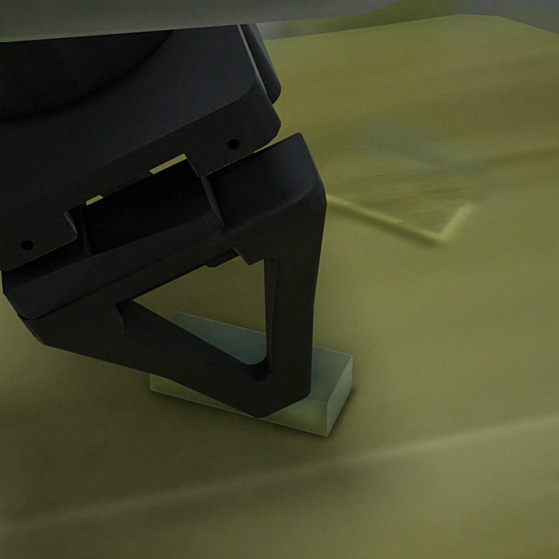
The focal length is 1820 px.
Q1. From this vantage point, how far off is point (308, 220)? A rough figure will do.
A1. 37 centimetres.

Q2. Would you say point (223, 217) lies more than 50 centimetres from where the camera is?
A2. No.

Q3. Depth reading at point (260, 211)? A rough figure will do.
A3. 37 centimetres.

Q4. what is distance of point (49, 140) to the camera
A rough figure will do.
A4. 36 centimetres.

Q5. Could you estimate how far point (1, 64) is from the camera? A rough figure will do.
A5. 36 centimetres.

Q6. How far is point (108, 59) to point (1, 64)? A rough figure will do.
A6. 2 centimetres.

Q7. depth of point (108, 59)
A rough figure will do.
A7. 36 centimetres.

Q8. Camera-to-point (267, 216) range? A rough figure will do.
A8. 36 centimetres.

